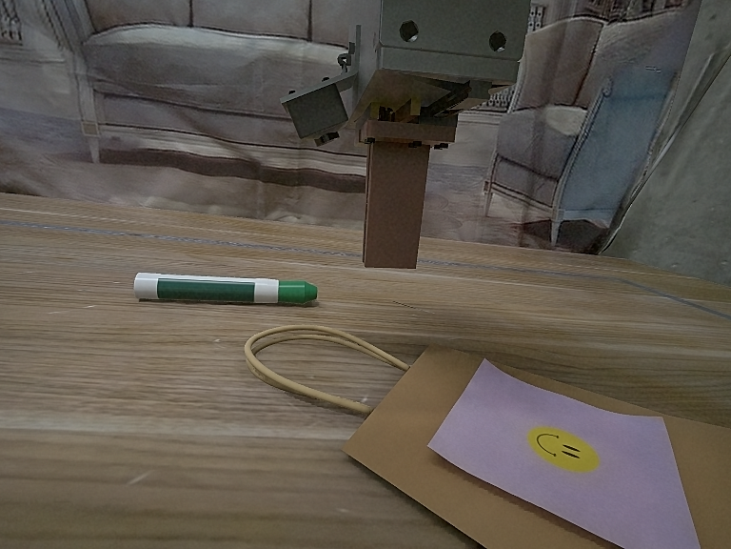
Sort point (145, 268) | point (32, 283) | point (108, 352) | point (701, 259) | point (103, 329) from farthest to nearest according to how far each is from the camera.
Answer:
point (701, 259)
point (145, 268)
point (32, 283)
point (103, 329)
point (108, 352)

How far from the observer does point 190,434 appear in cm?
13.6

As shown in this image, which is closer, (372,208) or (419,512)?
(419,512)

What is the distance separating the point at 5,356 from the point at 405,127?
20.6 cm

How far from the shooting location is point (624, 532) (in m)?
0.106

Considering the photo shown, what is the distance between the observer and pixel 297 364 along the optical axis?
0.195 m

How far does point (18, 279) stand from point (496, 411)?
0.325 metres

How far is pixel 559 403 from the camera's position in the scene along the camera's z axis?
0.168 meters

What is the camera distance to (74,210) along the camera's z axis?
58.1 cm

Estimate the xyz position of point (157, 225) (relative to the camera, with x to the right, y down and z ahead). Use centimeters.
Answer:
(-30.1, -7.1, 53.9)

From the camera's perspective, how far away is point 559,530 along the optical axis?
0.358 ft

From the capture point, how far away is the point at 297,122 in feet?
0.536

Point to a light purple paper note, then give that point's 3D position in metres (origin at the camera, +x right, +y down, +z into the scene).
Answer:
(497, 417), at (0.054, 0.059, 0.152)

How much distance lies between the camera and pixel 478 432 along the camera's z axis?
0.463ft

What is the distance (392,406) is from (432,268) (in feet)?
1.089

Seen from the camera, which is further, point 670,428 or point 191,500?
point 670,428

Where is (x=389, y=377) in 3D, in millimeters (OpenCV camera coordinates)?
(13, 54, 193)

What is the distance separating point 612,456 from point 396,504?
0.273 ft
